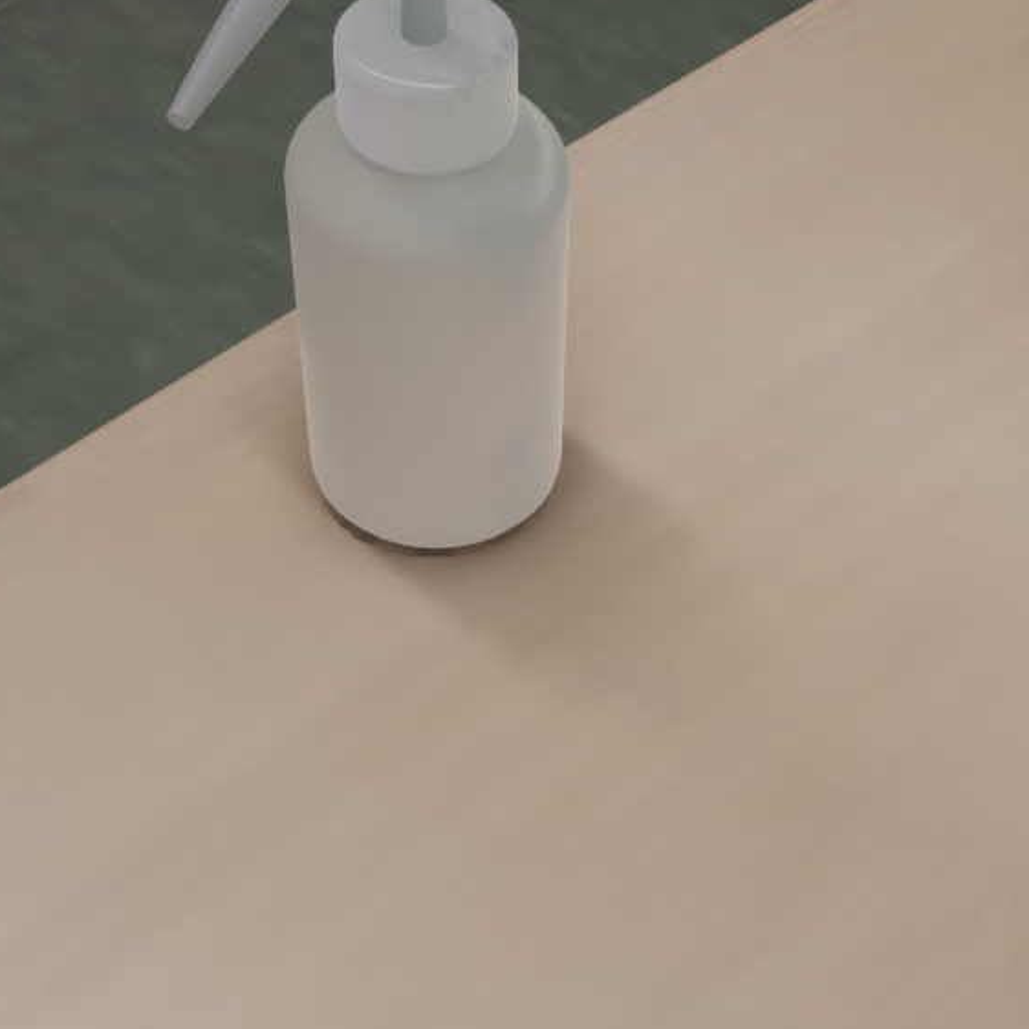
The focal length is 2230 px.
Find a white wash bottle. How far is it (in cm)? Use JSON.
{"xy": [484, 264], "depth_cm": 38.9}
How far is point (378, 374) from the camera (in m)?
0.41
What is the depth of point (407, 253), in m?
0.39
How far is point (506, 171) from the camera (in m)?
0.39
